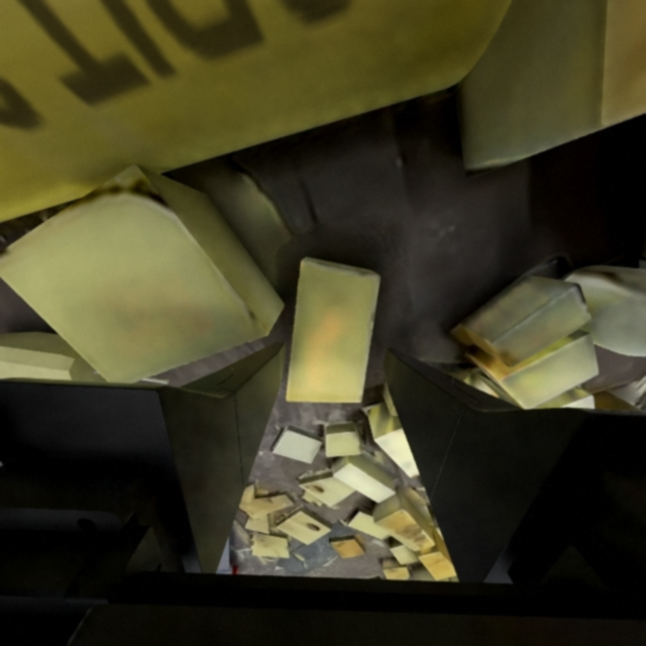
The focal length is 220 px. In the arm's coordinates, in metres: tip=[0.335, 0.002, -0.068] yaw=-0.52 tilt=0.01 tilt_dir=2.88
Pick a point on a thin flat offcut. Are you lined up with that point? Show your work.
Thin flat offcut: pixel (303, 531)
Going straight down, the gripper lands at: (334, 346)
Gap right in the image ≈ -0.010 m
Gap up in the image ≈ -0.158 m
Image right, in the arm's axes = (cos(yaw), sin(yaw)) = (cos(-0.52), sin(-0.52)) = (0.868, -0.497)
Image up, in the arm's axes = (-sin(yaw), cos(yaw)) = (0.497, 0.868)
Move = gap right × image right + gap up × image up = -0.010 × (0.868, -0.497) + (-0.158) × (0.497, 0.868) = (-0.087, -0.132) m
New position = tip + move = (0.335, 0.002) + (-0.087, -0.132) = (0.248, -0.130) m
Distance to move = √((-0.087)² + (-0.132)²) = 0.158 m
Lined up (within 0.02 m)? 0.158 ≥ 0.02, so no
